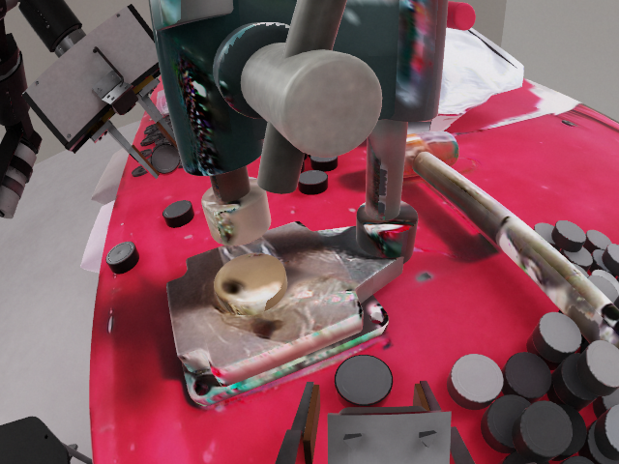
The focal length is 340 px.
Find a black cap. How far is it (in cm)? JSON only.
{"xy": [353, 385], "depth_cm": 18.9}
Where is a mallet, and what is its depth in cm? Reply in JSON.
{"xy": [440, 153], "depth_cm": 36.0}
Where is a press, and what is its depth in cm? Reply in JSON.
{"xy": [222, 70], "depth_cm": 9.6}
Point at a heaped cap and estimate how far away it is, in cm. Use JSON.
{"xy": [543, 434], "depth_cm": 14.7}
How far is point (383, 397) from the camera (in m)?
0.184
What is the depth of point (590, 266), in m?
0.265
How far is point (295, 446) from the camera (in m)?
0.113
